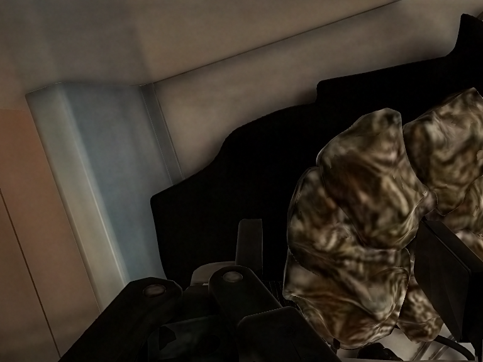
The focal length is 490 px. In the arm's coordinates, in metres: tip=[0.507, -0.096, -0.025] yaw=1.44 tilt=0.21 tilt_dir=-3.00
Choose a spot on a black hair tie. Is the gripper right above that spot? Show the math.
Black hair tie: at (452, 345)
Going straight down, the gripper lands at: (335, 237)
Gap right in the picture ≈ 0.064 m
Gap up in the picture ≈ -0.067 m
Picture right, in the arm's axes = (cos(yaw), sin(yaw)) = (cos(1.44), sin(1.44)) = (0.130, 0.991)
Picture up, in the arm's axes = (-sin(yaw), cos(yaw)) = (-0.991, 0.130)
Move = gap right × picture right + gap up × picture up = 0.064 × (0.130, 0.991) + (-0.067) × (-0.991, 0.130) = (0.075, 0.055) m
Goal = tip + move = (0.507, -0.096) + (0.075, 0.055) = (0.582, -0.041) m
Distance to move = √(0.075² + 0.055²) = 0.093 m
Lined up (within 0.02 m)? 0.093 ≥ 0.02, so no
